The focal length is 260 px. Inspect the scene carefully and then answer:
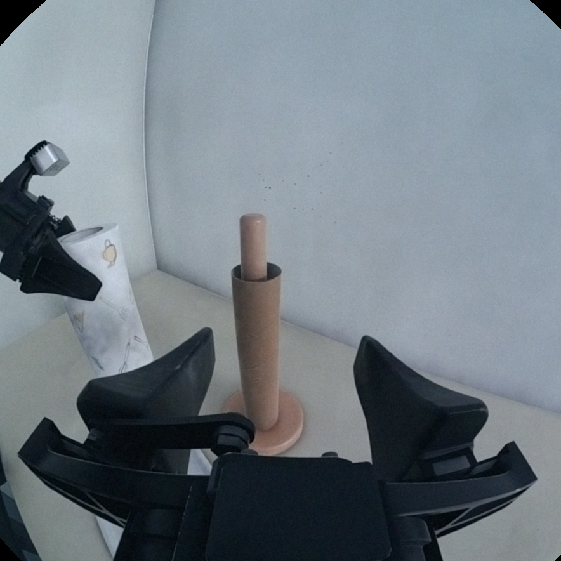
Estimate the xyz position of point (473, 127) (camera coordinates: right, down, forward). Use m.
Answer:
(0.290, -0.238, 0.272)

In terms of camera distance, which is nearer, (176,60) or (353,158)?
(353,158)

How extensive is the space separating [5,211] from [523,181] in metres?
0.621

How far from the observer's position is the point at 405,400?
0.070m

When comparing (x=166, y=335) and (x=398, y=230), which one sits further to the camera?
(x=166, y=335)

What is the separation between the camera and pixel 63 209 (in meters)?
0.567

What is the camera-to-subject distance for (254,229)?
0.228 m

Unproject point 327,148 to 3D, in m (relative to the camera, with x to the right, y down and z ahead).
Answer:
(0.082, -0.238, 0.426)

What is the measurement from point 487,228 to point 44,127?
1.049 meters

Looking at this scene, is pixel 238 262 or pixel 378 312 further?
pixel 238 262

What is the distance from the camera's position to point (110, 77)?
1.704 feet

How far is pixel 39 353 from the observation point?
46.2 centimetres

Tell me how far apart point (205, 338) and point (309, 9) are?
601 mm

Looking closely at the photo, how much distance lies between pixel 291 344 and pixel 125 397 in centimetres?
52.2

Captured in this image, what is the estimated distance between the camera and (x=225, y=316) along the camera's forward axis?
2.148 feet

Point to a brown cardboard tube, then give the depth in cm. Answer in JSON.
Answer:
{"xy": [255, 314], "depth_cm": 25.0}

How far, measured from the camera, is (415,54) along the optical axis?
0.268 metres

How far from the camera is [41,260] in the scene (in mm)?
154
